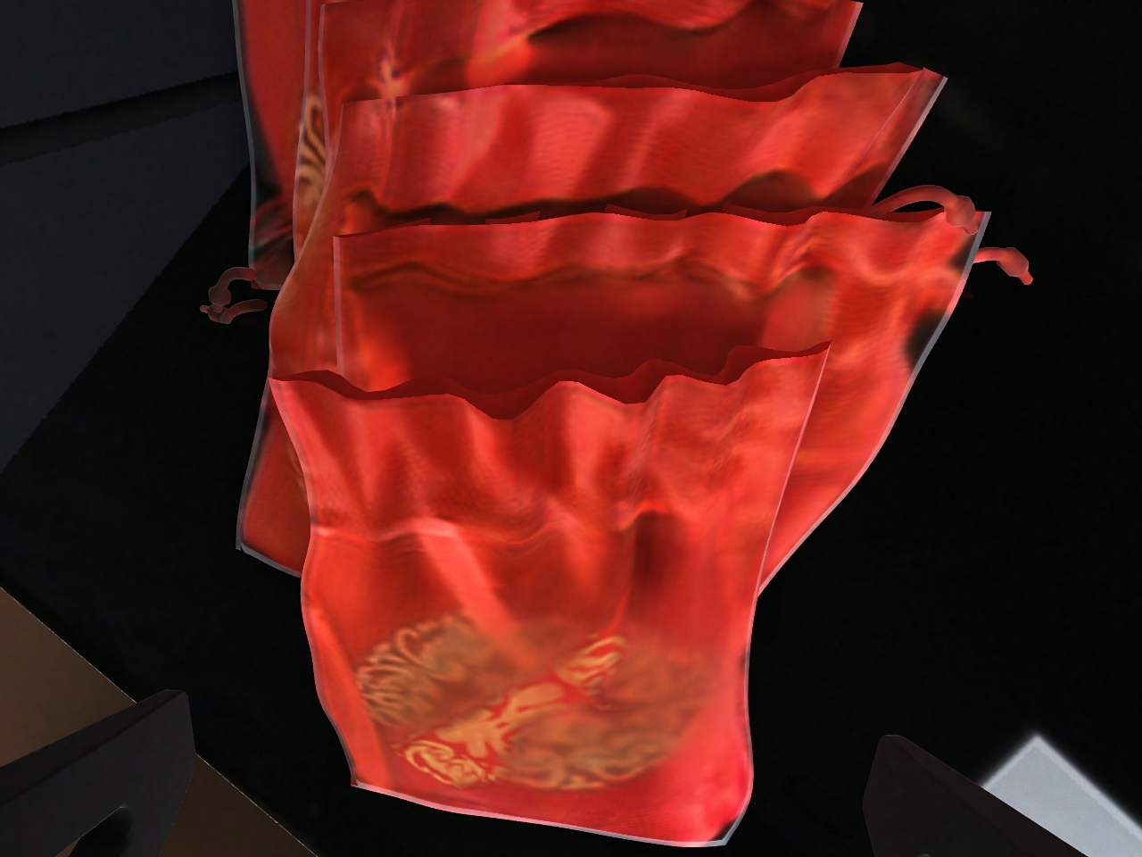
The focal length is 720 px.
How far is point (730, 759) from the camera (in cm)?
16.9
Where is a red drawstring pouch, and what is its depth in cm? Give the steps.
Position in the image: (574, 689)
Edge pixels: (303, 620), (758, 594)
Size in the image = sqrt((758 - 303)^2 + (620 - 594)^2) = 456 px
True size ≈ 9.5 cm
Depth = focal length * true size / size in the image = 720 * 9.5 / 456 = 15.0 cm
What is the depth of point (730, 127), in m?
0.109
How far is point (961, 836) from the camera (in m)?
0.082
